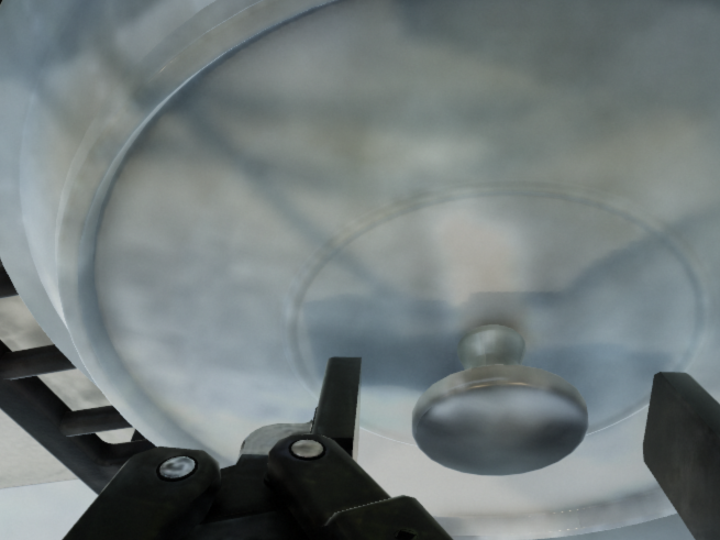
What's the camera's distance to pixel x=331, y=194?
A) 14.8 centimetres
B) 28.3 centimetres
A
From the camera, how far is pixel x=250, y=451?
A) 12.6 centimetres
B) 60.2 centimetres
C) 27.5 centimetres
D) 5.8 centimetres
A
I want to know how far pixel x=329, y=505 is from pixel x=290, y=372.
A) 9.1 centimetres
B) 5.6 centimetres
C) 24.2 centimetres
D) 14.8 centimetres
A
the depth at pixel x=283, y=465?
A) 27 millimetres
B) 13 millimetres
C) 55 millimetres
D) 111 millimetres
D
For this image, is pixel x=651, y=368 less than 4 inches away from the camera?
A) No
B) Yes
A
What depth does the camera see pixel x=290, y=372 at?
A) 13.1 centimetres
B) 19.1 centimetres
B
